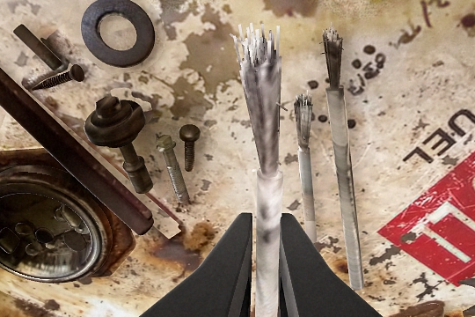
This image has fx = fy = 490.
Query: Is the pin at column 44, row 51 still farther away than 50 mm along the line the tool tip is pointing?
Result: yes
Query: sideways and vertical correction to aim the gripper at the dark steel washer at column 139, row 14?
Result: left: 51 mm, up: 27 mm
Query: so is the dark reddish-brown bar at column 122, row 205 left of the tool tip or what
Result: yes
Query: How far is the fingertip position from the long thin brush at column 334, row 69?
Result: 97 mm
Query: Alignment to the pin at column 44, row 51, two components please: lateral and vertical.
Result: left: 91 mm, up: 12 mm
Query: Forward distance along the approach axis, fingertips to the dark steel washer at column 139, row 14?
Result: 96 mm
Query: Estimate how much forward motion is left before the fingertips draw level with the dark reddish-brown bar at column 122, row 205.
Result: 90 mm
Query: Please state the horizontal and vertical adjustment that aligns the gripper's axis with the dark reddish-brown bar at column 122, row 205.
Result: left: 69 mm, down: 62 mm
